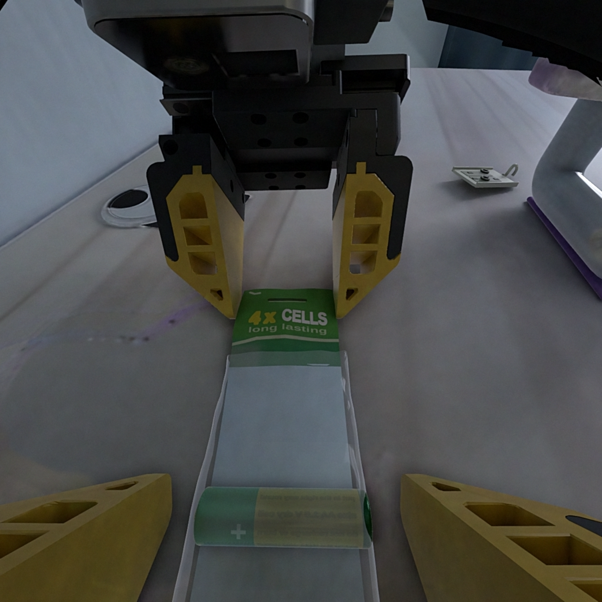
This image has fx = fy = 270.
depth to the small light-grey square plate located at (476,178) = 222 mm
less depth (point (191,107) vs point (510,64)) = point (191,107)
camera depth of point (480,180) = 220 mm
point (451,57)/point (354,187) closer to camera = point (354,187)
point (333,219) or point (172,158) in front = point (172,158)
